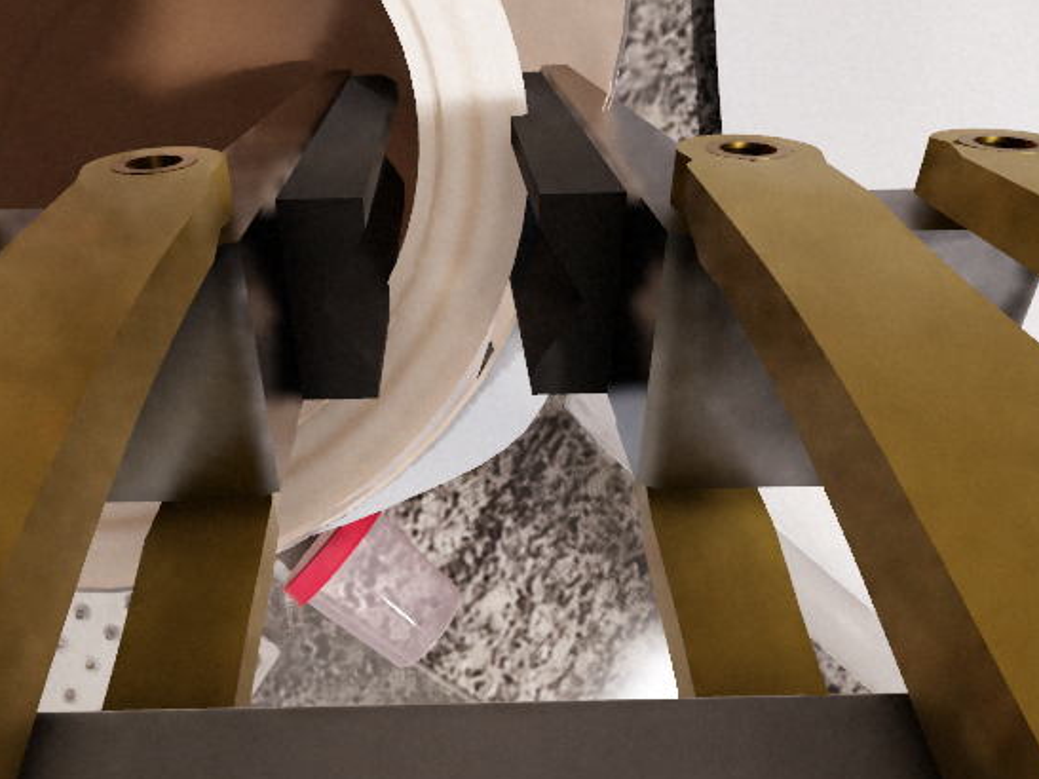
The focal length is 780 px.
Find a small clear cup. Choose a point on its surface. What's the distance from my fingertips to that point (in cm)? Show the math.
Where the fingertips would meet: at (448, 140), depth ≈ 12.7 cm
Small clear cup: at (390, 616), depth ≈ 30.5 cm
Forward = object depth - fingertip depth = 30.5 - 12.7 = 17.8 cm
Right of the fingertips ≈ -2.3 cm
Down from the fingertips ≈ 12.9 cm
Straight-line distance = sqrt(forward^2 + right^2 + down^2) = sqrt(17.8^2 + (-2.3)^2 + 12.9^2) = 22.1 cm
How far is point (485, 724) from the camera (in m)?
0.021
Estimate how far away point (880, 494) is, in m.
0.023
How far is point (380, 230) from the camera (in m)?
0.103
